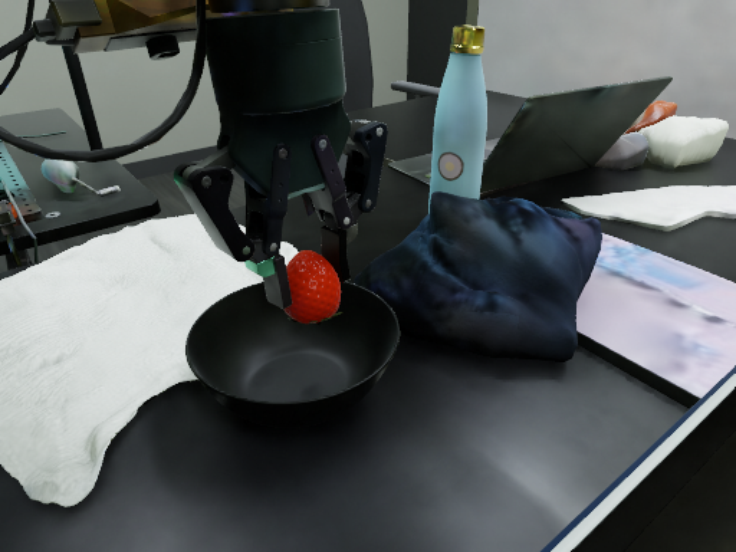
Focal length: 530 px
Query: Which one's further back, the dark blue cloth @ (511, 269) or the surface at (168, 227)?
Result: The surface at (168, 227)
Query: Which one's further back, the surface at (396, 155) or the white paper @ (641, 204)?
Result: The surface at (396, 155)
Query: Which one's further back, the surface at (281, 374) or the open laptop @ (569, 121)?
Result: The open laptop @ (569, 121)
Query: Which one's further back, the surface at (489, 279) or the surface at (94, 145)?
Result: The surface at (94, 145)
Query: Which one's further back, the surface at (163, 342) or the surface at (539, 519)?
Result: The surface at (163, 342)
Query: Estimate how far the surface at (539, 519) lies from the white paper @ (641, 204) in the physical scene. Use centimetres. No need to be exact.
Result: 59 centimetres
